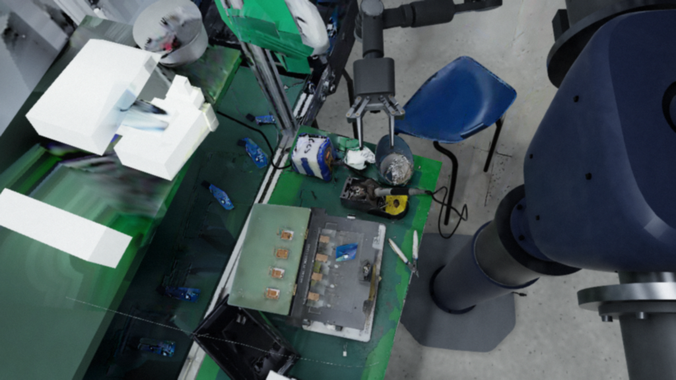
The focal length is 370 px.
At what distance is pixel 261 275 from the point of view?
860 millimetres

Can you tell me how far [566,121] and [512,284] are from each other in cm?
55.4

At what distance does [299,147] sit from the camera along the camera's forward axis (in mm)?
1009

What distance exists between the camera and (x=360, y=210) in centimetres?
102.5

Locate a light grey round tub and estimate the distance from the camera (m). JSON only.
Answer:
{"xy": [175, 22], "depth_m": 0.766}

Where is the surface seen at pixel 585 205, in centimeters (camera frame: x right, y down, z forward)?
(26.8, 1.7, 40.5)

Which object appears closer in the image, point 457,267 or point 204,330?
point 204,330

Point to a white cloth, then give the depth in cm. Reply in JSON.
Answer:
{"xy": [354, 156], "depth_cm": 105.7}

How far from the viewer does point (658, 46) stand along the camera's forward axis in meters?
0.39

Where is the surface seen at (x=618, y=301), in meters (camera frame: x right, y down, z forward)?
(0.281, 0.112, 0.375)

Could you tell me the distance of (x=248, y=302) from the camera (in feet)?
2.76

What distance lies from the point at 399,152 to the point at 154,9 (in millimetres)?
659

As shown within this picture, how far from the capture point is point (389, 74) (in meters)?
0.80

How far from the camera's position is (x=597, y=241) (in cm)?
39.7

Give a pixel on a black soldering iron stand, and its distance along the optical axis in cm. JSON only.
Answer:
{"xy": [358, 197], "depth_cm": 104.2}

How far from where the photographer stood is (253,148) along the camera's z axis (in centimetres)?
113.6

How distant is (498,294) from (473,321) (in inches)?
24.85

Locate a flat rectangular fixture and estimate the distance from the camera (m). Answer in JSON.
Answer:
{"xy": [340, 291], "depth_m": 0.851}

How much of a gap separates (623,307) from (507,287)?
0.56 meters

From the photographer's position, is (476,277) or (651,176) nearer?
(651,176)

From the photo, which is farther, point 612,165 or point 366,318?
point 366,318
